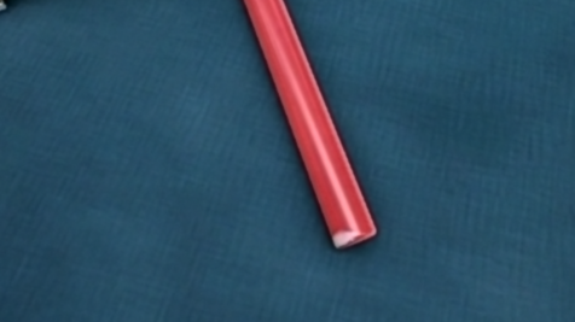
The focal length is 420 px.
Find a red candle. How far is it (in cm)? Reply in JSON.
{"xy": [358, 222], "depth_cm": 13.6}
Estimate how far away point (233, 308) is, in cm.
13.7
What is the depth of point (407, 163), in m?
0.160
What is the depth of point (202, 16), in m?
0.176
